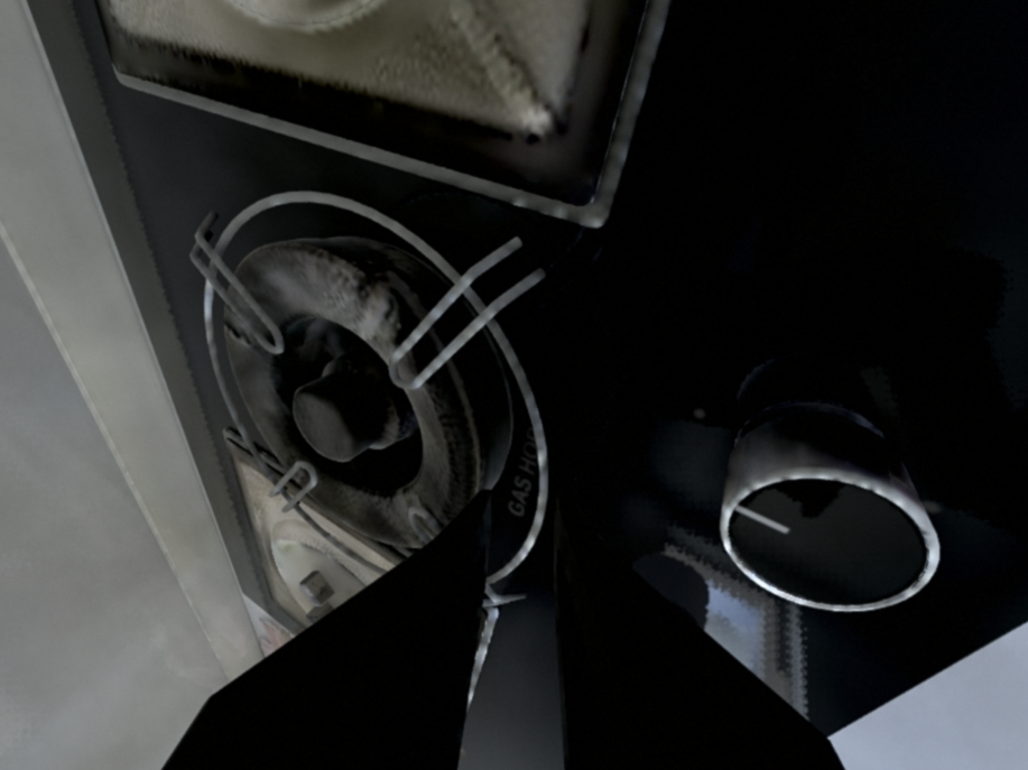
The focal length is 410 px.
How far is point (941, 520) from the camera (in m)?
0.103
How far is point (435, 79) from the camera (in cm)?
11.0
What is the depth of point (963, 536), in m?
0.102
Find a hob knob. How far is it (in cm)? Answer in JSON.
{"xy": [809, 540], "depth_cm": 8.5}
